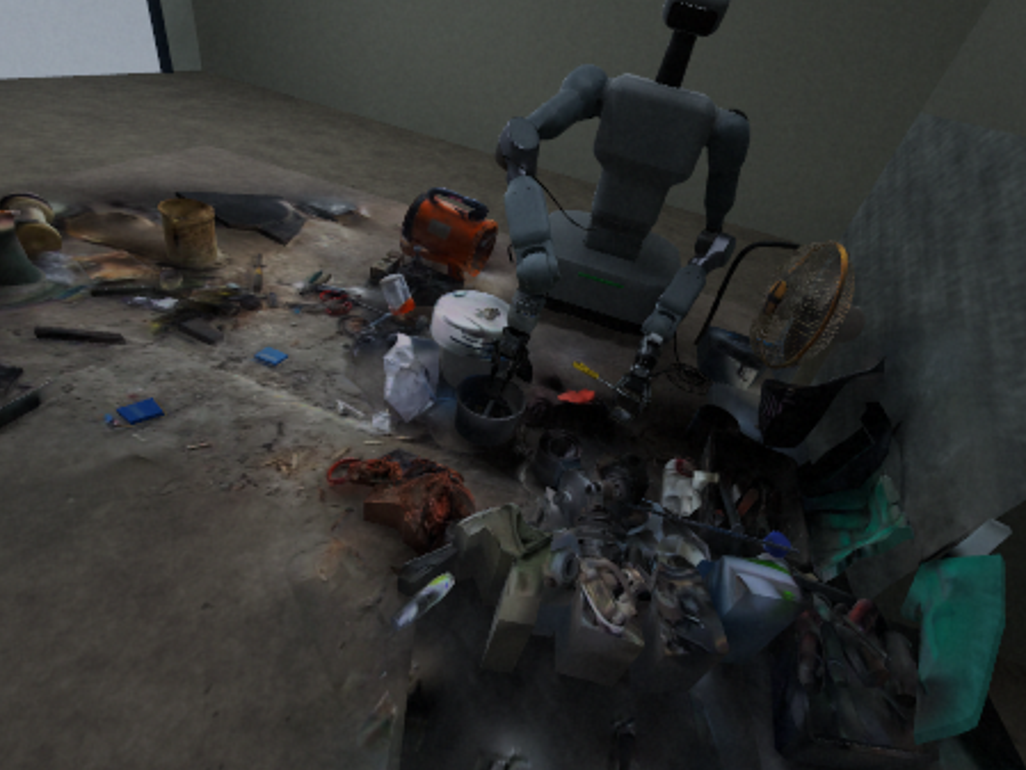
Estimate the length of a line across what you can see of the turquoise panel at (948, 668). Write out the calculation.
True span ≈ 32.2 cm
Edges: (944, 737), (958, 543)
Span in pixels = √((958 - 944)² + (737 - 543)²) = 195 px
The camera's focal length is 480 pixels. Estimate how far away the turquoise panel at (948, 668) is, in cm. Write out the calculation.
Distance = focal length × true span / span in pixels = 480 × 32.2 / 195 = 79.3 cm
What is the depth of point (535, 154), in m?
1.160
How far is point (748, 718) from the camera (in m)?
0.809
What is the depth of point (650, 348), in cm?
145.4
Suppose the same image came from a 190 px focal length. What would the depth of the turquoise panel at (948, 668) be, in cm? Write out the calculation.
Distance = focal length × true span / span in pixels = 190 × 32.2 / 195 = 31.4 cm
